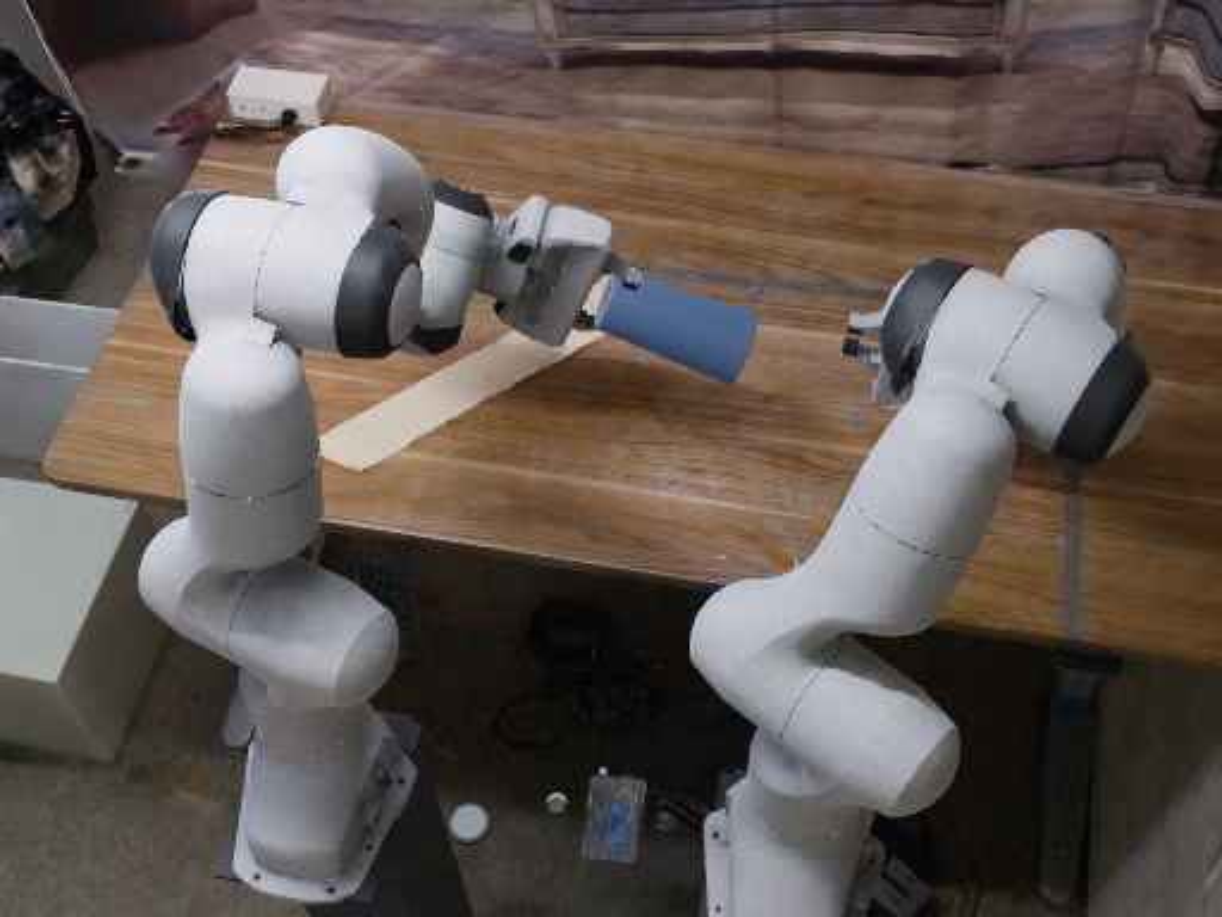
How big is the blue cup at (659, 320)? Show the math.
Physical size ~ 17.7 cm
Edges: (599, 300), (749, 350)
Size in the image = sqrt((749 - 599)**2 + (350 - 300)**2) = 158 px
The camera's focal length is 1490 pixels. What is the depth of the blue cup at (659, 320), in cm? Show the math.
Depth = focal length * physical size / size in the image = 1490 * 17.7 / 158 = 166.9 cm
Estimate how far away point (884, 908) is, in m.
2.353
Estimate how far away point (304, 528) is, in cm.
123.2
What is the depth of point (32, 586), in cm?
243.1
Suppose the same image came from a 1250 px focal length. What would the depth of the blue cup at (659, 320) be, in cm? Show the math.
Depth = focal length * physical size / size in the image = 1250 * 17.7 / 158 = 140.0 cm
